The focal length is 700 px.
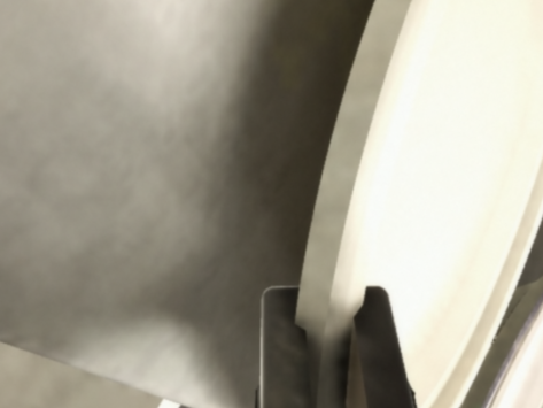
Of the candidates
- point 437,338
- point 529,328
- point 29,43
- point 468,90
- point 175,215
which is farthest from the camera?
point 529,328

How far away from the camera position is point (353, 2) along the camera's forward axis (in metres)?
0.13

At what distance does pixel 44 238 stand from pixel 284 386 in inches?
1.50

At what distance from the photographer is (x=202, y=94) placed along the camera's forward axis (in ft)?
0.36

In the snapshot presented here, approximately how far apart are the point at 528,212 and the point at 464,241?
0.102ft

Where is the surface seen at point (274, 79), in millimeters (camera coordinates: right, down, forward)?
(1, -22, 122)

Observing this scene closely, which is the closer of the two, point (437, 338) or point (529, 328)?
point (437, 338)

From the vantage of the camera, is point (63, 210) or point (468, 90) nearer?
point (63, 210)

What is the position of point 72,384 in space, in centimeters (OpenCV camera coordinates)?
(-7.7, 7.0, 27.5)

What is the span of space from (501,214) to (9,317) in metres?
0.18

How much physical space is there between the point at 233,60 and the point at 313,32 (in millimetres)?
22

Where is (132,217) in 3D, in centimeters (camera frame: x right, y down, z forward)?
(-2.1, 0.2, 10.6)

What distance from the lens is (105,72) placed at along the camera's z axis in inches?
3.61

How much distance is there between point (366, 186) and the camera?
0.10 m

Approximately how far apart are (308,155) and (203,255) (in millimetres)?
31

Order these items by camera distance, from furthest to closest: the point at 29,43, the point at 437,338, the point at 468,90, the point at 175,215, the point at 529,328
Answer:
the point at 529,328 → the point at 437,338 → the point at 468,90 → the point at 175,215 → the point at 29,43

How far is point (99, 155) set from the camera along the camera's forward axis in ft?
0.32

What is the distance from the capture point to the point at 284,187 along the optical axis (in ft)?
0.45

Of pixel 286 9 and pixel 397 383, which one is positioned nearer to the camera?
pixel 397 383

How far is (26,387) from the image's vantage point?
0.926 ft

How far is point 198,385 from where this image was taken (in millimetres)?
140

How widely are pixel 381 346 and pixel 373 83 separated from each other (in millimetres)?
38

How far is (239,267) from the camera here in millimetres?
136
